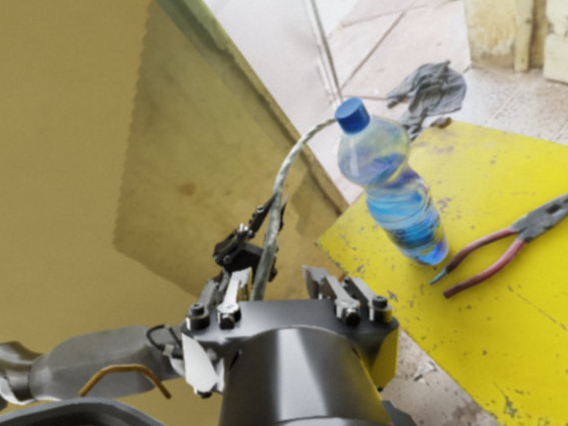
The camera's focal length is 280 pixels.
The left/right displacement of the blue water bottle at (379, 169) relative to the tool tip is 10.9 cm right.
The lateral offset of the long grey rod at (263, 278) from the gripper fingertips is 1.1 cm left.
In the wrist camera view, aligning the jaws with the pliers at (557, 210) takes a move of 38.7 cm right and 3.3 cm up.
Measured from the fingertips, the spot at pixel (419, 245) is 26.7 cm away.
Centering the claw on the spot at pixel (111, 376) means moving it 24.2 cm left and 21.5 cm down.
The gap from the gripper tips to the spot at pixel (461, 281) is around 33.4 cm.
